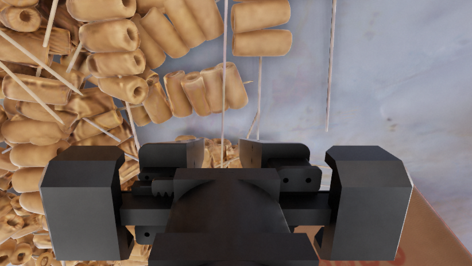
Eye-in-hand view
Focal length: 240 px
- If the end effector should aim straight at point (2, 185), what in-plane move is needed? Answer in inches. Format: JSON Positive means right and up.
- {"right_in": -9.6, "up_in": -2.6}
- Is the separation between point (123, 175) and the tool tip below 6 inches? Format: JSON
- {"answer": true}
- Can you tell me how I should move the hand, sideways, vertically and forward or back, to get to point (425, 200)? Answer in inches. Format: JSON Use signs: + is right and up and forward.
- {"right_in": 8.8, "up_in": -3.1, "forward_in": 0.9}
- How far must the jaws travel forward to reach the level of point (2, 185)? Answer in inches. Format: JSON
- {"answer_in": 1.4}
